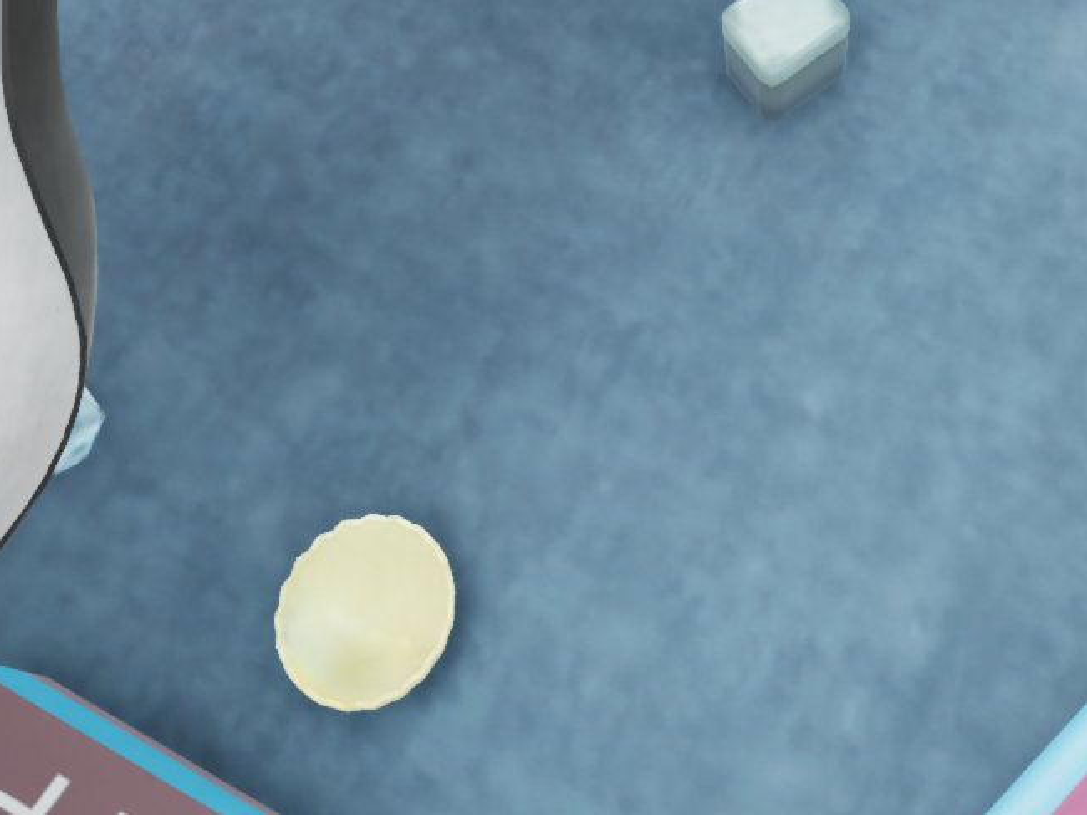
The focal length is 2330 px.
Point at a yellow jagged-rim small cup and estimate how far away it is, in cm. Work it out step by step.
Pixel: (336, 599)
Edge pixels: (297, 687), (432, 540)
Apparent size = √((432 - 297)² + (687 - 540)²) = 200 px
Actual size ≈ 5.0 cm
Distance = focal length × actual size / apparent size = 2330 × 5.0 / 200 = 58.2 cm
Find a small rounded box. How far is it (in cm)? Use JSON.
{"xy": [788, 59], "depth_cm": 63.8}
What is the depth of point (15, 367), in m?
0.33
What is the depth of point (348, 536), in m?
0.60
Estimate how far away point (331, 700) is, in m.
0.58
